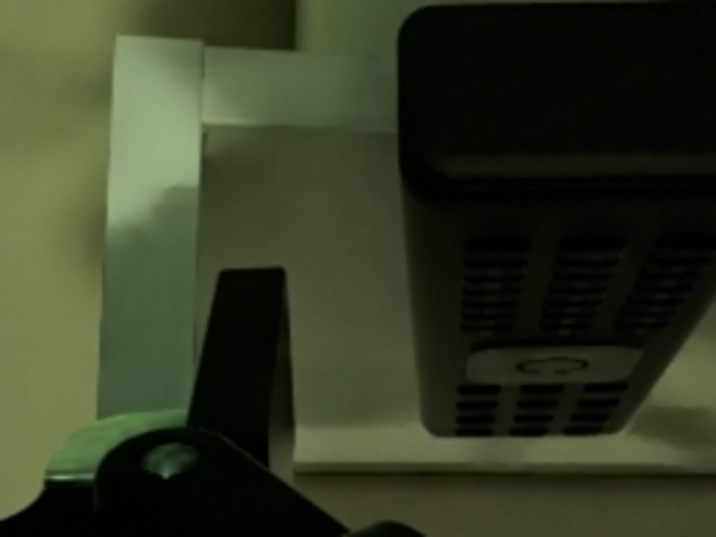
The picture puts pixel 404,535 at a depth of 9.7 centimetres.
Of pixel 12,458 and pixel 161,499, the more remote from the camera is pixel 12,458.
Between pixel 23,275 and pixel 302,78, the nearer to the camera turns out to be pixel 302,78.
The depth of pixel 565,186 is 17.6 centimetres.
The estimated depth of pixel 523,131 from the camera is 17.6 centimetres.
